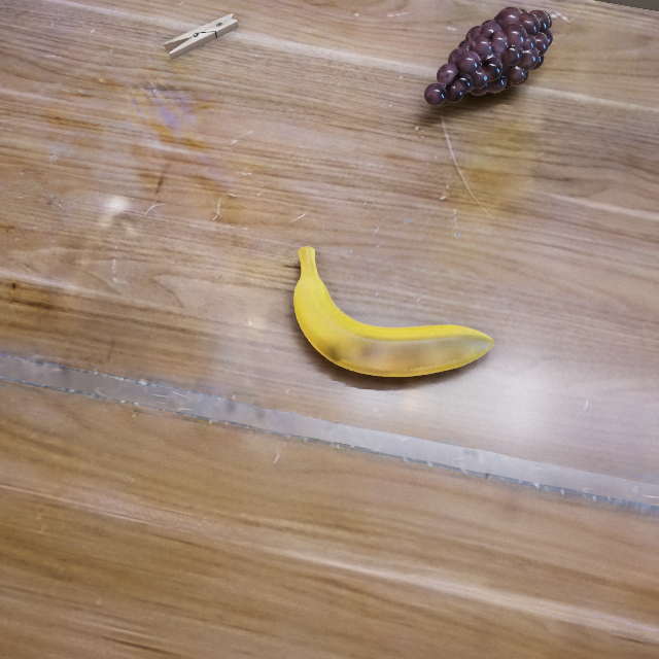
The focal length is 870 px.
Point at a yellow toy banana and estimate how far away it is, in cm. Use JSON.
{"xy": [412, 354], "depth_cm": 68.2}
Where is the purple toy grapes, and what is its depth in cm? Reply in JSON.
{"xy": [518, 34], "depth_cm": 74.5}
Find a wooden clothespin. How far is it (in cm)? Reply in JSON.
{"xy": [189, 39], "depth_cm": 81.6}
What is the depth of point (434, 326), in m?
0.699
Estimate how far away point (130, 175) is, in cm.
78.0
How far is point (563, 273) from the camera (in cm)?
74.3
